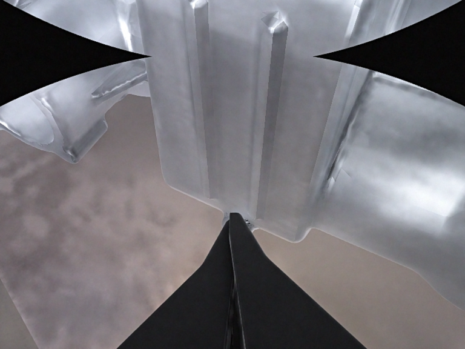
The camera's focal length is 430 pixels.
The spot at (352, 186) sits 8 cm from the gripper's fingertips.
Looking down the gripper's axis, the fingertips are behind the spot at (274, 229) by 7 cm.
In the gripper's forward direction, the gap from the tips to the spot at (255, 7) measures 3 cm.
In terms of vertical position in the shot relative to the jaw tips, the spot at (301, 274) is further down.
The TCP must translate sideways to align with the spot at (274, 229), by 2 cm right.
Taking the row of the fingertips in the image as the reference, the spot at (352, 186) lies above it.
